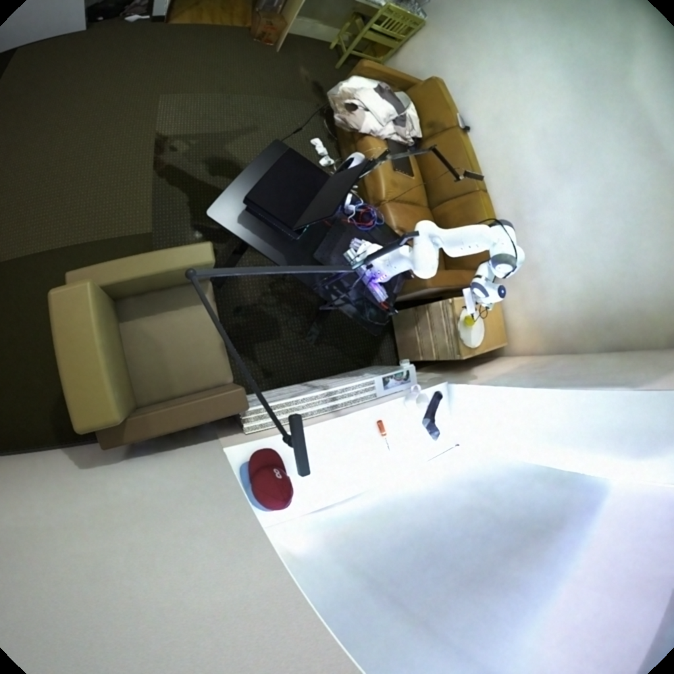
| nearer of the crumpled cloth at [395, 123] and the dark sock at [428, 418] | The dark sock |
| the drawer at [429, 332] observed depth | 2.09 meters |
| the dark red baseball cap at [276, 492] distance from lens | 1.09 meters |
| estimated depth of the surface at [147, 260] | 1.14 meters |
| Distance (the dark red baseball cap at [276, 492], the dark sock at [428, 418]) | 0.91 meters |
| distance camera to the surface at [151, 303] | 1.36 meters |
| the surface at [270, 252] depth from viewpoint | 1.35 meters |
